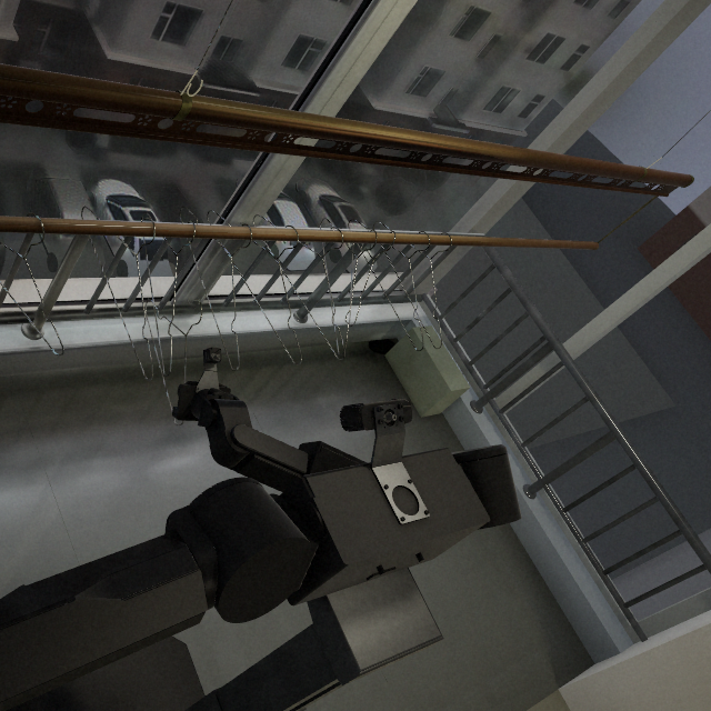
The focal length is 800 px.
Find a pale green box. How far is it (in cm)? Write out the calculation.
Position in the image: (442, 381)
Opposite edges: (402, 385), (450, 355)
Apparent size = sqrt((450 - 402)^2 + (385 - 355)^2) = 57 px
Real size ≈ 23.6 cm
Distance from the camera = focal length * real size / apparent size = 800 * 23.6 / 57 = 331.2 cm
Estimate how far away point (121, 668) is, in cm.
181.4
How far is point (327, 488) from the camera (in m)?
0.909
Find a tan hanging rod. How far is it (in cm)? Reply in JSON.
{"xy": [441, 241], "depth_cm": 196.1}
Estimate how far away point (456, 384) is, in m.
3.224
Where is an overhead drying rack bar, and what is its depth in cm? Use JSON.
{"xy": [80, 88], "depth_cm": 105.2}
